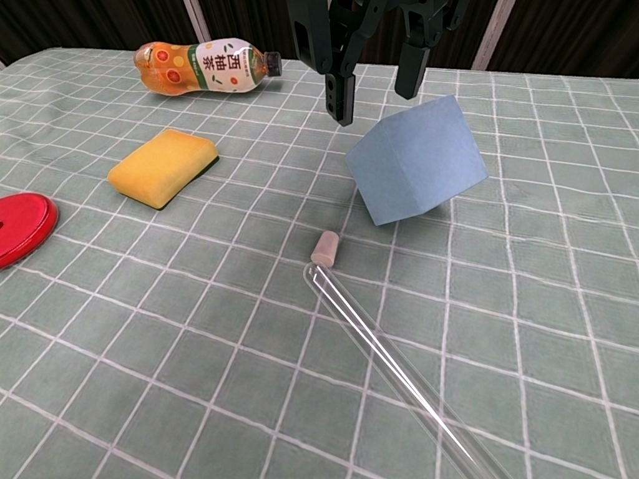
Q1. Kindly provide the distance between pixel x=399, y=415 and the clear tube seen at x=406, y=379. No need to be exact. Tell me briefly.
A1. Close to 1 inch.

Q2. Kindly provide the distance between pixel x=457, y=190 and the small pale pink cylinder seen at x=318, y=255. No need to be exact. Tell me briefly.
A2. Close to 5 inches.

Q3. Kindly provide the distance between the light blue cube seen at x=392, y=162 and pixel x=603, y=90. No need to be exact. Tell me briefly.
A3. Close to 16 inches.

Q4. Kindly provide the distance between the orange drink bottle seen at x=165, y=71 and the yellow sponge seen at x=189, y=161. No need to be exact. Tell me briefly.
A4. Close to 8 inches.

